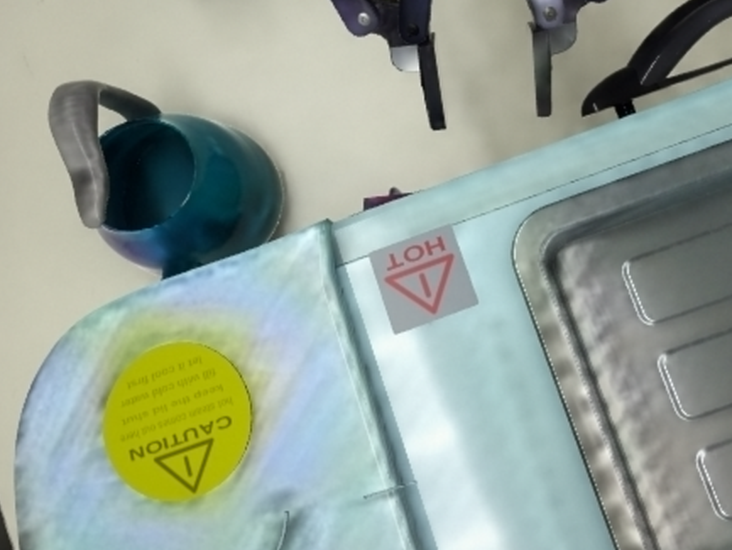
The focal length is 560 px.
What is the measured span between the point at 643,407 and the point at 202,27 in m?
0.426

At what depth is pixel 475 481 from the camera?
189mm

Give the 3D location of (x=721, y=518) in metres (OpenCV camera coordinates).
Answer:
(0.123, 0.083, 0.174)

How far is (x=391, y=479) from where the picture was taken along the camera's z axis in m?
0.191

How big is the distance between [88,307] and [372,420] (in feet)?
1.108

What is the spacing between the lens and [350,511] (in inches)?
7.60

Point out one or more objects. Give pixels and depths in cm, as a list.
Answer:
- teal kettle [217,180]: 38.0 cm

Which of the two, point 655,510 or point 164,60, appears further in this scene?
point 164,60

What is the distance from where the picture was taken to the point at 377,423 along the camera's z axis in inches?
7.70

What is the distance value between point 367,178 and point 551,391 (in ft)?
0.873

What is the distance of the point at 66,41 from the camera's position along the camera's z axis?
1.605 ft

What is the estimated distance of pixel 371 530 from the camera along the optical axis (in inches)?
7.51

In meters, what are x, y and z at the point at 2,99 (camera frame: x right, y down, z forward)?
(-0.272, -0.139, 0.498)

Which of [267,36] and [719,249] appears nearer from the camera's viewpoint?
[719,249]

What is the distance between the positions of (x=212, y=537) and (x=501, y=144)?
30.6cm

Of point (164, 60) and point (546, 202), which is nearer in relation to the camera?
point (546, 202)

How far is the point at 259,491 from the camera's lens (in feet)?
0.662

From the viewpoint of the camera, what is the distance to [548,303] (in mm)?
186
